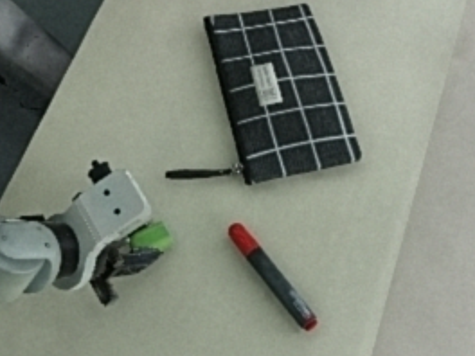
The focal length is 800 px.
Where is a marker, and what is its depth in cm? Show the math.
Location: (288, 290)
Endpoints: (250, 249), (314, 328)
Size in pixels = sqrt((314 - 250)^2 + (328 - 249)^2) = 102 px
Physical size ≈ 9.6 cm
Distance from the camera = focal length * physical size / size in pixels = 800 * 9.6 / 102 = 75.3 cm
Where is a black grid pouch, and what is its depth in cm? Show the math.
Location: (263, 97)
Endpoints: (223, 102), (336, 77)
Size in pixels = sqrt((336 - 223)^2 + (102 - 77)^2) = 116 px
Physical size ≈ 12.6 cm
Distance from the camera = focal length * physical size / size in pixels = 800 * 12.6 / 116 = 86.9 cm
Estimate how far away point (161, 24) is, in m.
0.908
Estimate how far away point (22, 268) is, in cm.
61.9
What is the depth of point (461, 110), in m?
0.874
